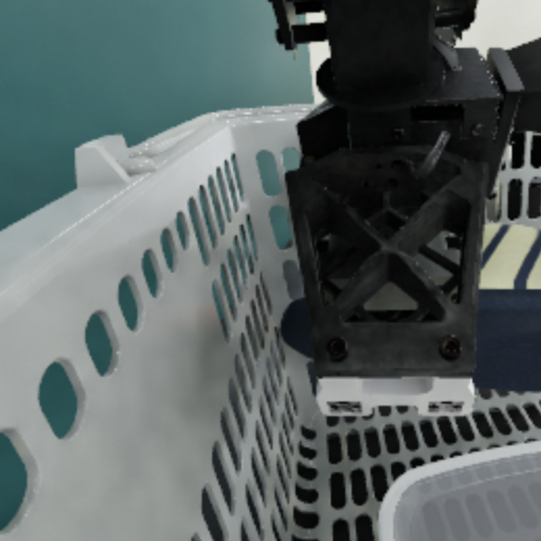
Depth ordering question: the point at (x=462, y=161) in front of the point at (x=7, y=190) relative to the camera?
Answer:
Yes
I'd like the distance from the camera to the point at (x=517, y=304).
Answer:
The camera is 17.6 cm from the point at (x=517, y=304).
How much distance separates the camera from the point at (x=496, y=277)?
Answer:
About 18.3 cm from the camera.
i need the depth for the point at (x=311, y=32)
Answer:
It's 10.0 cm away.
